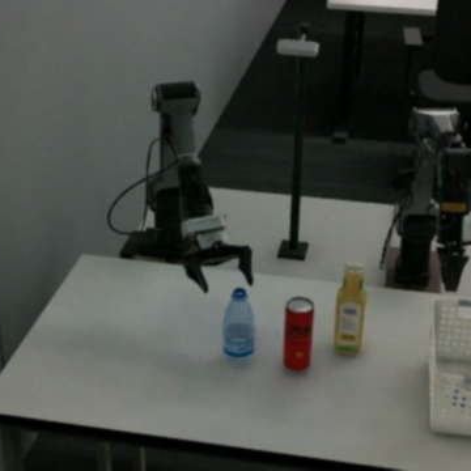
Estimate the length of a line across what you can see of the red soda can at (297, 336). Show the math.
Physical size ~ 15.2 cm
Edges: (296, 372), (299, 297)
Size in the image = sqrt((299 - 296)**2 + (372 - 297)**2) = 75 px
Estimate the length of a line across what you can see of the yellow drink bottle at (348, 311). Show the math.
Physical size ~ 6.3 cm
Edges: (335, 310), (366, 313)
Size in the image = sqrt((366 - 335)**2 + (313 - 310)**2) = 31 px
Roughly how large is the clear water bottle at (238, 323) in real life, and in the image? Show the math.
Physical size ~ 15.9 cm
Edges: (238, 287), (238, 365)
Size in the image = 365 - 287 = 78 px
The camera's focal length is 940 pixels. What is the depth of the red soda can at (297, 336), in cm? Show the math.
Depth = focal length * physical size / size in the image = 940 * 15.2 / 75 = 190.5 cm
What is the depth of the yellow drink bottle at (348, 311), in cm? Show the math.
Depth = focal length * physical size / size in the image = 940 * 6.3 / 31 = 191.0 cm
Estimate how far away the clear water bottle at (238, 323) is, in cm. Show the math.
Depth = focal length * physical size / size in the image = 940 * 15.9 / 78 = 191.6 cm
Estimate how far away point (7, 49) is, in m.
2.299
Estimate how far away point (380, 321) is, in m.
2.039
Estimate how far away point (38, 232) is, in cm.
262.9
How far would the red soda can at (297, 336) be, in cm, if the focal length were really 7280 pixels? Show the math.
Depth = focal length * physical size / size in the image = 7280 * 15.2 / 75 = 1475.4 cm
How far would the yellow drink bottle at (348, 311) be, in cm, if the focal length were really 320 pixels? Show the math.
Depth = focal length * physical size / size in the image = 320 * 6.3 / 31 = 65.0 cm
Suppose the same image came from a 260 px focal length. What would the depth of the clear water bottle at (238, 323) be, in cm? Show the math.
Depth = focal length * physical size / size in the image = 260 * 15.9 / 78 = 53.0 cm
